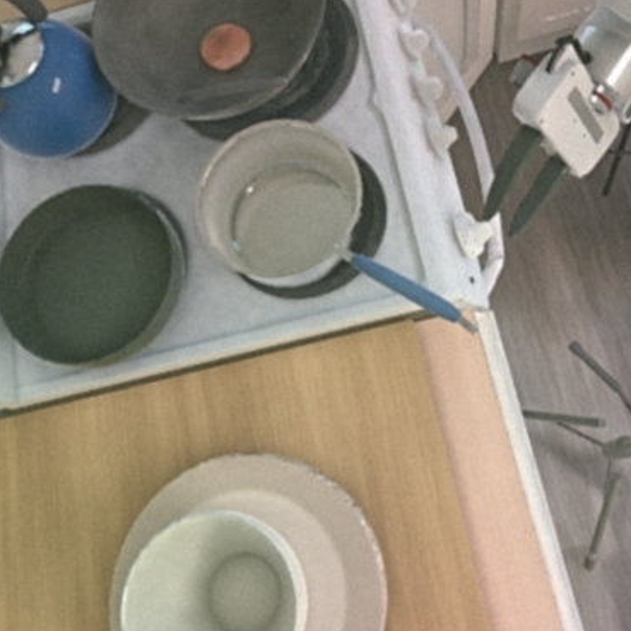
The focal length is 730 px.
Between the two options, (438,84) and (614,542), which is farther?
(614,542)

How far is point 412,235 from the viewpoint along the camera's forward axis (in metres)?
0.778

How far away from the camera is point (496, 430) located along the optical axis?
76.5cm

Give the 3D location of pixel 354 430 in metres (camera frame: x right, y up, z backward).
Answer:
(0.042, -0.120, -0.771)

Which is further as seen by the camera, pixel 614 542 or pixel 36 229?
pixel 614 542

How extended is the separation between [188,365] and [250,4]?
1.446 feet

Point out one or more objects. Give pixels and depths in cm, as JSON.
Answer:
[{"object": "dark pan", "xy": [94, 257], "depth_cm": 82.4}, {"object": "blue kettle", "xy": [60, 89], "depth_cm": 78.8}, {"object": "white bowl", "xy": [236, 630], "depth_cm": 69.5}, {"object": "silver metal pot", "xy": [305, 176], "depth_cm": 80.4}]

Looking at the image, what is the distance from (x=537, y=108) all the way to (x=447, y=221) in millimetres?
166

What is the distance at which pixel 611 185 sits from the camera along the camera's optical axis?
1.643 m

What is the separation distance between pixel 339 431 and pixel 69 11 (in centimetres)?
64.1

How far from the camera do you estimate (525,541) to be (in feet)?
2.411

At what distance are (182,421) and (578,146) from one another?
1.755 ft

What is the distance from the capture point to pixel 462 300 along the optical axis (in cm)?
77.5

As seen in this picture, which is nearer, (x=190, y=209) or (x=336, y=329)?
(x=336, y=329)

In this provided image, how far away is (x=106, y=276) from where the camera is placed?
0.817m

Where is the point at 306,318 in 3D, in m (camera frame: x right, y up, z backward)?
(-0.009, -0.003, -0.776)

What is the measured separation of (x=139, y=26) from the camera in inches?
33.80

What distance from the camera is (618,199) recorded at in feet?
5.453
